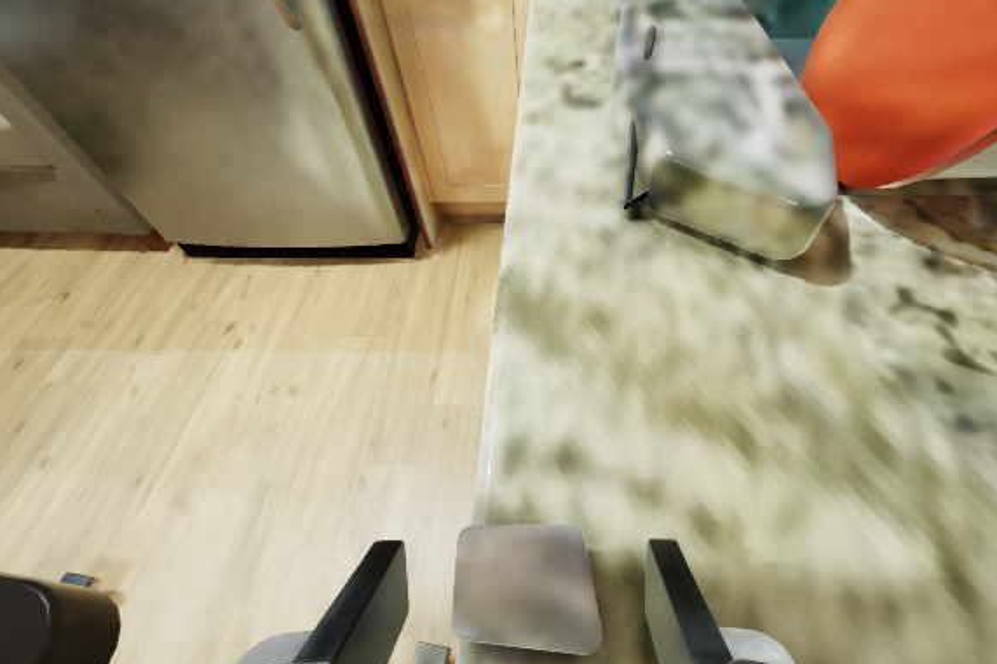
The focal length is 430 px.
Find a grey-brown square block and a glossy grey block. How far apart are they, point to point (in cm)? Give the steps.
Grey-brown square block: at (513, 565), depth ~ 11.1 cm
Glossy grey block: at (710, 115), depth ~ 20.3 cm
Difference across the image ~ 18.8 cm
Depth difference = 20.3 - 11.1 = 9.2 cm
Straight-line distance = sqrt(difference across the image**2 + depth difference**2) = sqrt(18.8**2 + 9.2**2) = 20.9 cm
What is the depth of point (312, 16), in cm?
86.7
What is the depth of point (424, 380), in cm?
116.1
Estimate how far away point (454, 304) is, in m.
1.316
